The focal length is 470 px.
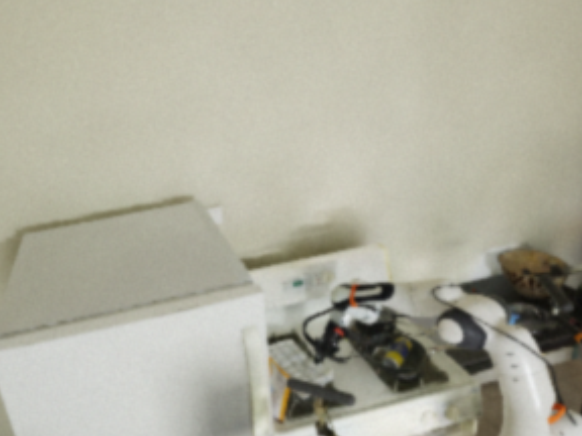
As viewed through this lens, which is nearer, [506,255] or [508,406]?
[508,406]

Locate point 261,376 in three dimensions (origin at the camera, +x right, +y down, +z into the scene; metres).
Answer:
(-0.089, 0.434, 1.301)

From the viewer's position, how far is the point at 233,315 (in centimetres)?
124.3

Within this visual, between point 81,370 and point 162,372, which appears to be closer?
point 81,370

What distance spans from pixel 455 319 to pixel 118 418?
939 mm

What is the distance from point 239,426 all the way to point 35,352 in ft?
2.09

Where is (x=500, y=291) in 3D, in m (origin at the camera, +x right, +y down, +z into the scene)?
(1.006, 0.381, 2.734)

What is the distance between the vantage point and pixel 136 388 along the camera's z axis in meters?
1.20

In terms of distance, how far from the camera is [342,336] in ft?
6.02

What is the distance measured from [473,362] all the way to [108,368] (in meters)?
1.65

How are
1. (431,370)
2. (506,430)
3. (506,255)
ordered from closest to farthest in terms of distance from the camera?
(506,430)
(431,370)
(506,255)

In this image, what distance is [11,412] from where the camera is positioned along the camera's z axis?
1088 millimetres

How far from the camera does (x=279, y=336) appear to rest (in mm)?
2084

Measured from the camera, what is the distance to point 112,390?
1175 mm

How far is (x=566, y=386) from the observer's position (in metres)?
3.19

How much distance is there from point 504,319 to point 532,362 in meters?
0.14

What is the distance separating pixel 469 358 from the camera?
7.409 feet
